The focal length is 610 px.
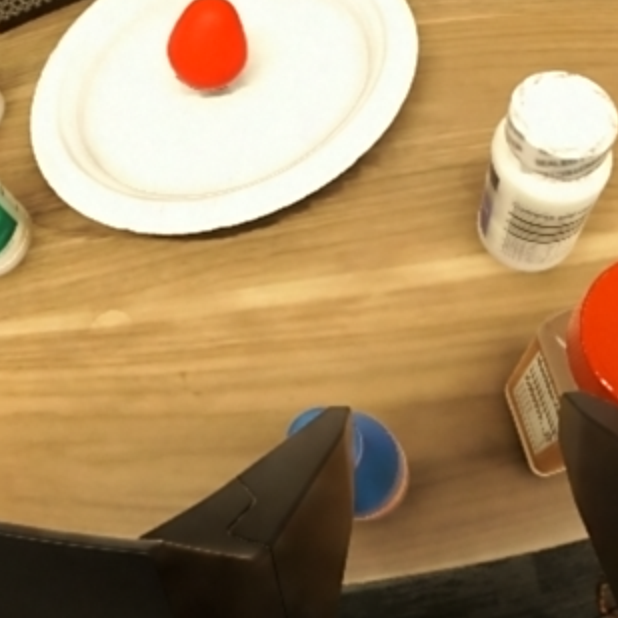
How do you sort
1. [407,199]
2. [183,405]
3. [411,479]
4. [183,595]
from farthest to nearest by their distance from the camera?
[407,199] > [183,405] > [411,479] > [183,595]

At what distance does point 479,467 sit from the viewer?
0.748 feet

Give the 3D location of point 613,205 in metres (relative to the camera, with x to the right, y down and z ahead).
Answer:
(0.143, -0.048, 0.259)

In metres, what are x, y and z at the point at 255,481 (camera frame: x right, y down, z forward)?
(-0.007, 0.022, 0.077)

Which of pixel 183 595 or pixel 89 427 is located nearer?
pixel 183 595

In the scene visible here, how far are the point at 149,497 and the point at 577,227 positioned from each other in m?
0.21

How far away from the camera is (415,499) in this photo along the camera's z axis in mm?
228

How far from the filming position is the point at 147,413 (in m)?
0.26

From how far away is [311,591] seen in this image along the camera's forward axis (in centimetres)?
7.4

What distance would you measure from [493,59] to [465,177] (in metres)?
0.08

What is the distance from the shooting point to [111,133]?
1.042ft

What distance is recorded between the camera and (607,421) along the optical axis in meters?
0.08

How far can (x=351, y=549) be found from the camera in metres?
0.22

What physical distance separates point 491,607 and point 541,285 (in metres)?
1.10

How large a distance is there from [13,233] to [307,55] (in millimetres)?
184

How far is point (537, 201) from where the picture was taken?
0.20 m

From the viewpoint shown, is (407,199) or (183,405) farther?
(407,199)

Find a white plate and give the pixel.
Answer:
(223, 151)
